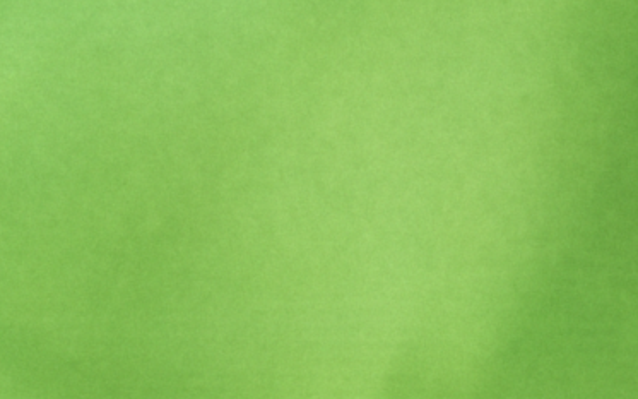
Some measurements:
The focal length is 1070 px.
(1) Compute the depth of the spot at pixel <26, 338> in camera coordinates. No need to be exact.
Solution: 0.17 metres
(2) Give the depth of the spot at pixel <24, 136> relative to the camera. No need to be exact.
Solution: 0.16 metres
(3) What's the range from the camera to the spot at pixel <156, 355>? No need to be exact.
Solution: 0.17 metres
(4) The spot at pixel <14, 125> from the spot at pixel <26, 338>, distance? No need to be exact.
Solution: 0.03 metres
